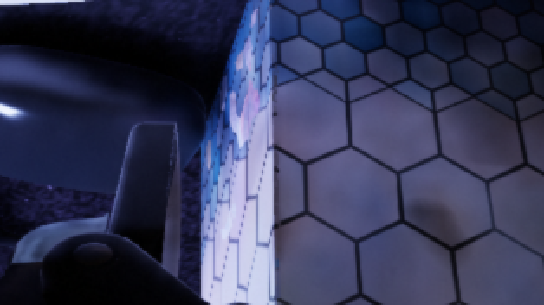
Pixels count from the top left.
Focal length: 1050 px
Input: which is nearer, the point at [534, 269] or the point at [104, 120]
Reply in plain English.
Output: The point at [534, 269] is closer.
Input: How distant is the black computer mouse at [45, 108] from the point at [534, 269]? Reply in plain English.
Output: Best guess: 0.167 m.
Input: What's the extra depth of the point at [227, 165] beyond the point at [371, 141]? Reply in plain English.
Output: Approximately 0.059 m.
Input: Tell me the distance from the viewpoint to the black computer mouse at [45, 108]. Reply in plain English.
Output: I'd say 0.350 m.
